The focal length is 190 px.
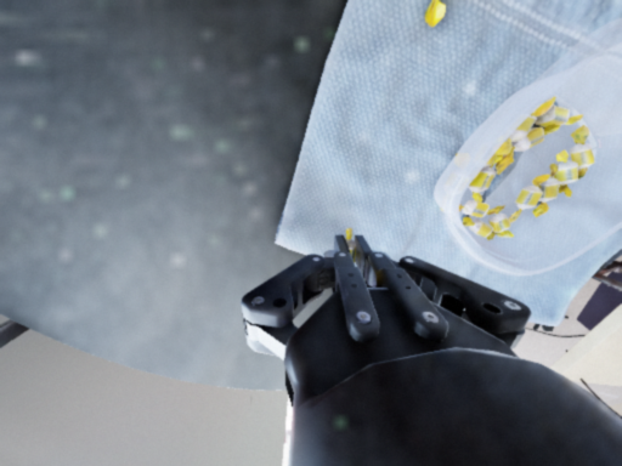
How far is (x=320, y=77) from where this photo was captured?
0.18 m

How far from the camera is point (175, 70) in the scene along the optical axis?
0.18 meters

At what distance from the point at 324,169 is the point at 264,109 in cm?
8.3

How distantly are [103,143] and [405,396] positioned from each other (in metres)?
0.32

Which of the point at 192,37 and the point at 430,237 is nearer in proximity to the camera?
the point at 192,37

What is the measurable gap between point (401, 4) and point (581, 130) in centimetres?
20.5

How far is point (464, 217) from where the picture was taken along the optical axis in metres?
0.22

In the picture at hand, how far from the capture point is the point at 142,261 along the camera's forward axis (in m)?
0.26

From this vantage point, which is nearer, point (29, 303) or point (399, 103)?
point (399, 103)

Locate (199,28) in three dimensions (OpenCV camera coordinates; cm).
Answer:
(-9.6, -17.8, 16.4)

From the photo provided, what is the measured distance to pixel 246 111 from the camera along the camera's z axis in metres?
0.19

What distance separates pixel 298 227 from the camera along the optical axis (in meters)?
0.21

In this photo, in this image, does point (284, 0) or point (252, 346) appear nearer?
point (252, 346)

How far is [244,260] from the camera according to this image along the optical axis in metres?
0.26

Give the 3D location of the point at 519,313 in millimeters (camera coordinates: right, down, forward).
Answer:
(88, 34, 80)

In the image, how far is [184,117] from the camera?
0.626ft

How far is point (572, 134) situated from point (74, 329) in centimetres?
71.1
